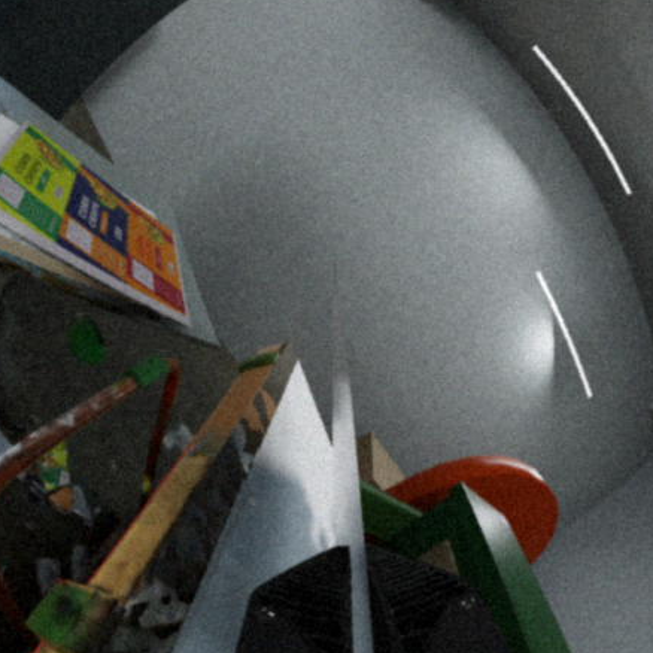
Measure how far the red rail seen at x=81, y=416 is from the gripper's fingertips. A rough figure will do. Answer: 41 cm.
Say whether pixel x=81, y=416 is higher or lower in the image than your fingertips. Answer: Higher.
